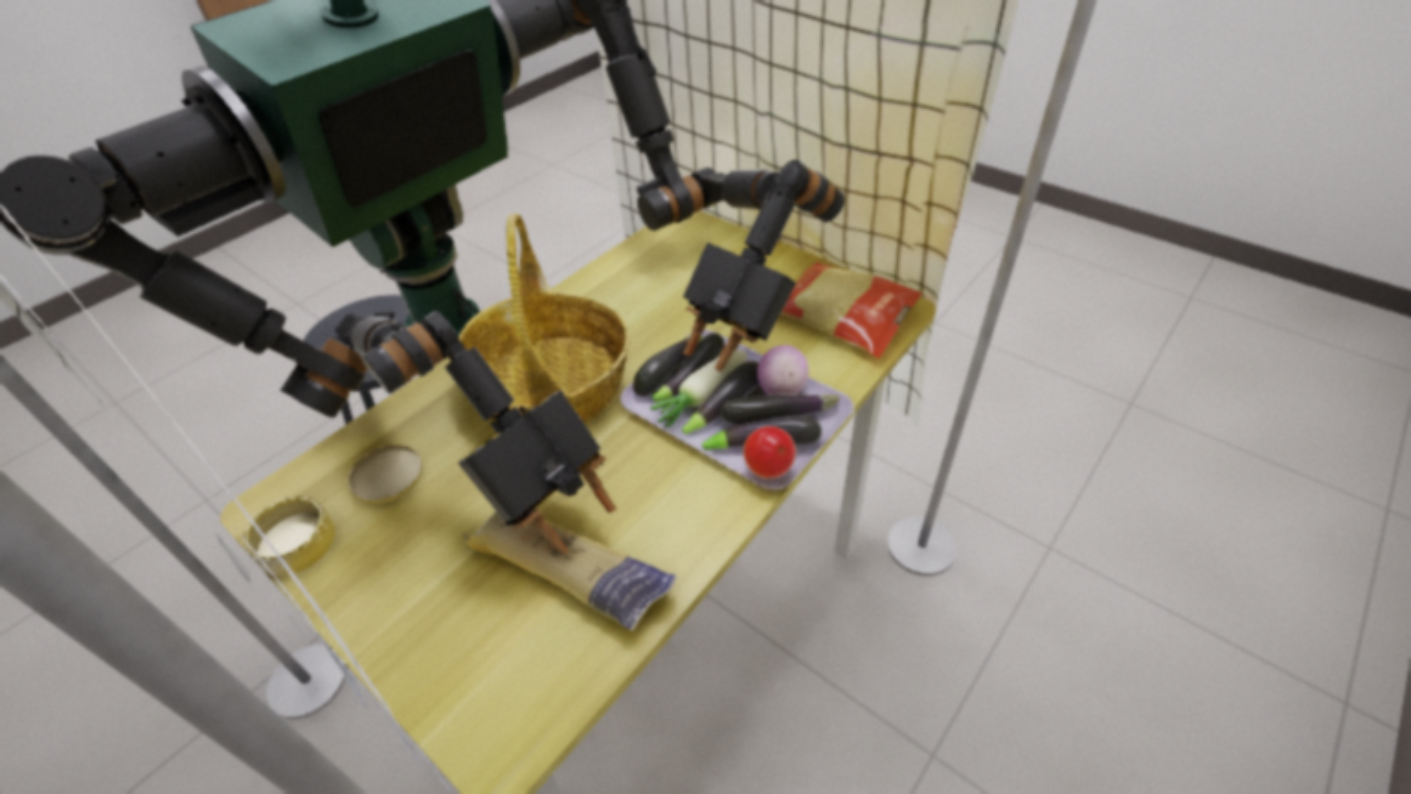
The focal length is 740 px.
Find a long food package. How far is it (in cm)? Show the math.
Location: (592, 572)
Edge pixels: (477, 529), (653, 602)
Apparent size = √((653 − 477)² + (602 − 529)²) = 191 px
Real size ≈ 24.0 cm
Distance from the camera = focal length × real size / apparent size = 740 × 24.0 / 191 = 93.0 cm
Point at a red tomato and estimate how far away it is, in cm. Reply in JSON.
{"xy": [759, 458], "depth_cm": 95.5}
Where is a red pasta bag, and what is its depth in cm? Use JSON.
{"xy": [853, 318], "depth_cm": 117.9}
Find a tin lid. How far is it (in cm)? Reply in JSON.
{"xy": [392, 465], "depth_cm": 104.3}
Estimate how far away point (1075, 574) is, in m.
1.708
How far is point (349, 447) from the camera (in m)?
1.075
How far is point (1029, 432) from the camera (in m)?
2.016
